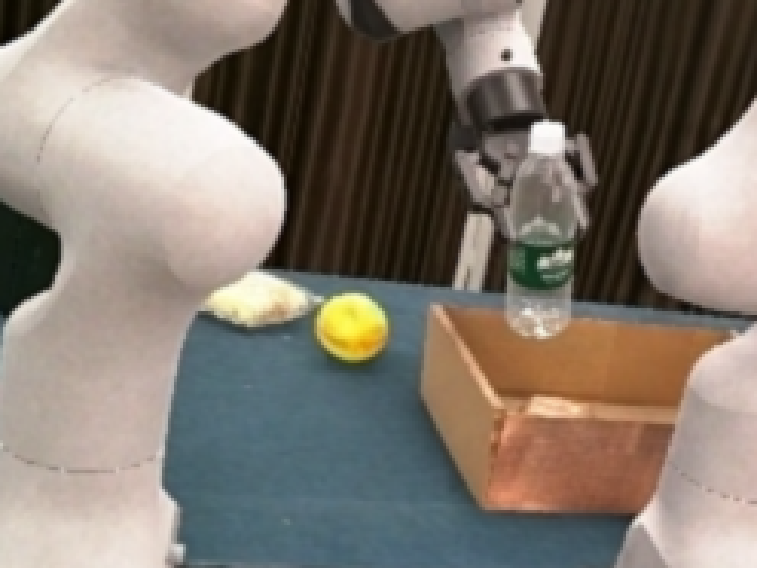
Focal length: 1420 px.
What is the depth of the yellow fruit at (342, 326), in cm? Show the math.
Real size ≈ 7.4 cm
Endpoints: (318, 326), (386, 326)
Apparent size = 386 − 318 = 68 px
Distance = focal length × real size ÷ apparent size = 1420 × 7.4 ÷ 68 = 154.5 cm
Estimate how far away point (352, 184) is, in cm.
213.2
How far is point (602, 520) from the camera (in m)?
1.349
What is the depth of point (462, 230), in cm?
224.0
